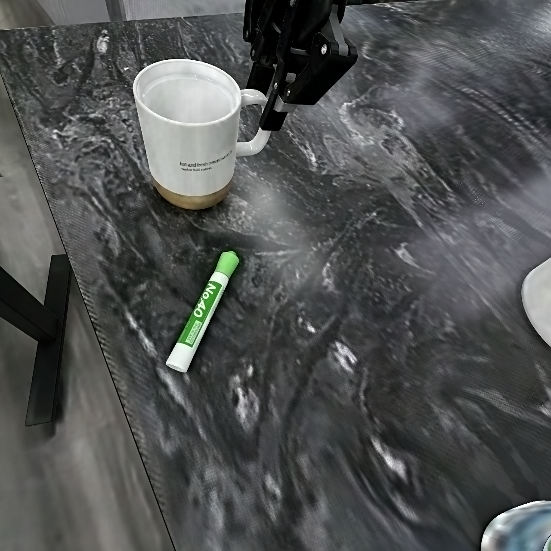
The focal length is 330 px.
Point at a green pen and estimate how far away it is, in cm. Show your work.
Location: (198, 315)
Edge pixels: (174, 369), (225, 274)
Size in pixels = √((225 - 174)² + (369 - 274)²) = 108 px
Real size ≈ 9.3 cm
Depth = focal length × real size / size in pixels = 330 × 9.3 / 108 = 28.4 cm
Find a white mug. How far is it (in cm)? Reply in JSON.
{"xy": [184, 170], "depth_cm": 29.4}
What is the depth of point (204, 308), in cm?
28.8
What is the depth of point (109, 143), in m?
0.38
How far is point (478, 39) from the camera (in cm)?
70.2
